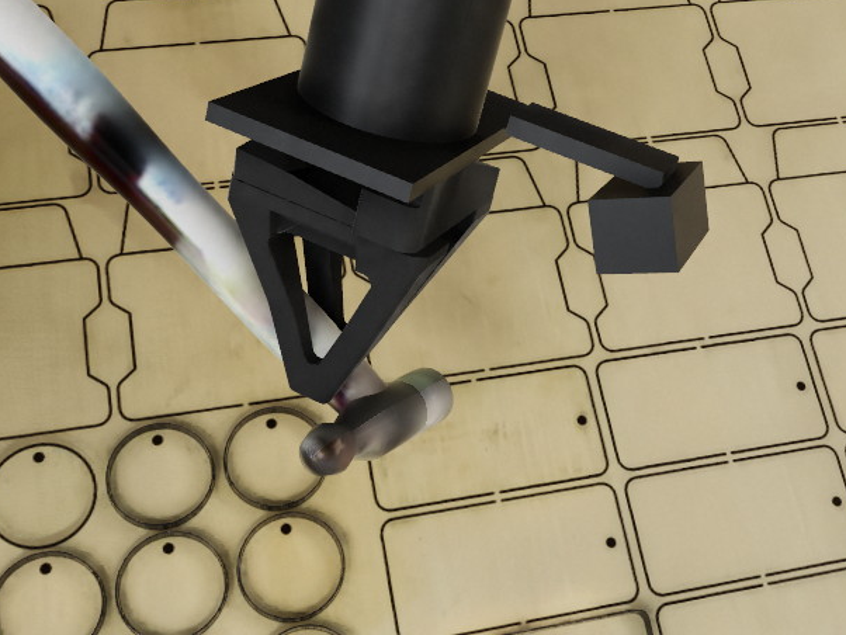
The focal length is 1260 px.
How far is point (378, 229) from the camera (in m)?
0.362
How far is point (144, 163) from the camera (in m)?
0.422
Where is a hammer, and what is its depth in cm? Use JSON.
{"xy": [228, 264], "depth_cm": 41.8}
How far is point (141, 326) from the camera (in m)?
0.544
